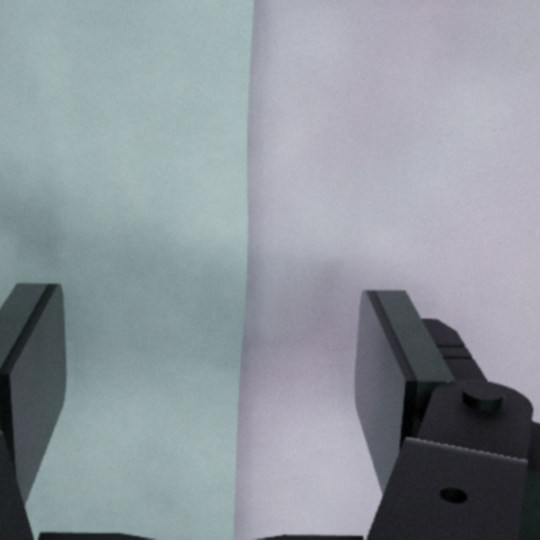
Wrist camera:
How far do you have to raise or lower the gripper, in its own frame, to point straight at the surface at <205, 130> in inches? Count up as positive.
Answer: 1.3
In which direction and by how much should the end effector translate sideways to align with the surface at <134, 29> in inches? Count left as positive.
Answer: 0.5
How far in front of the tool tip does the surface at <205, 130> sit along the tool axis, ignoring sideways offset in inches?
Answer: 0.7
What's the distance to the surface at <134, 29> from the camera position in inches?
Answer: 6.1
